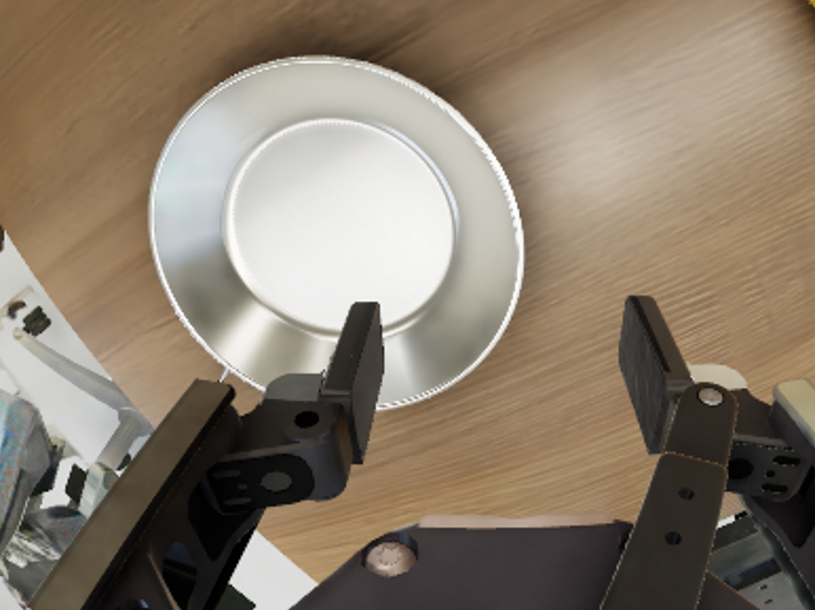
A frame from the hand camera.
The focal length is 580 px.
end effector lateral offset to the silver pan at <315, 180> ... 0.07 m to the left
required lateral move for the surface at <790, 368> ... right
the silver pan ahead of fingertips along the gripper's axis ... 0.07 m
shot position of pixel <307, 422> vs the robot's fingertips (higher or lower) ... lower
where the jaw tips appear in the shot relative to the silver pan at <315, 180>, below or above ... below
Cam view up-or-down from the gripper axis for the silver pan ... up
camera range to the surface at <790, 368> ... 0.25 m
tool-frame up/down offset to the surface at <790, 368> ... 0.08 m down
